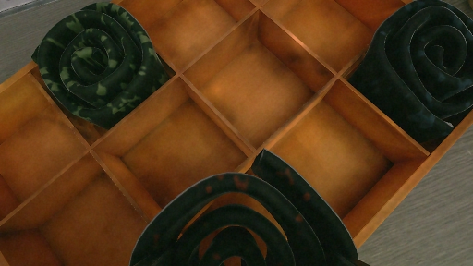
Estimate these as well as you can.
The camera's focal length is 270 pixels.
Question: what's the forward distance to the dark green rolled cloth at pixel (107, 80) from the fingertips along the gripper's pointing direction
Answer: Approximately 100 mm.

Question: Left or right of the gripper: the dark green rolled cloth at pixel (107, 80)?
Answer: Left.

